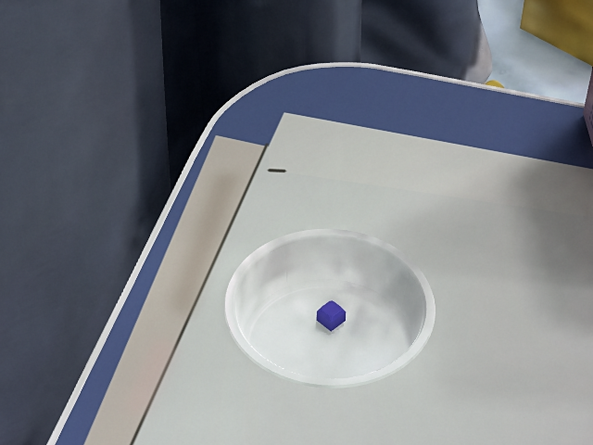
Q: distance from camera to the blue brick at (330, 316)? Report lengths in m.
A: 0.629m
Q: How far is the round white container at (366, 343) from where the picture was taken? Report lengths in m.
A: 0.631m
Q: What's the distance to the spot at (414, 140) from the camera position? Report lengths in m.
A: 0.680m
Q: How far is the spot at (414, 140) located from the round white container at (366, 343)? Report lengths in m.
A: 0.098m
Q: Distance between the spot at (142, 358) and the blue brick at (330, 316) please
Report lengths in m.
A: 0.079m
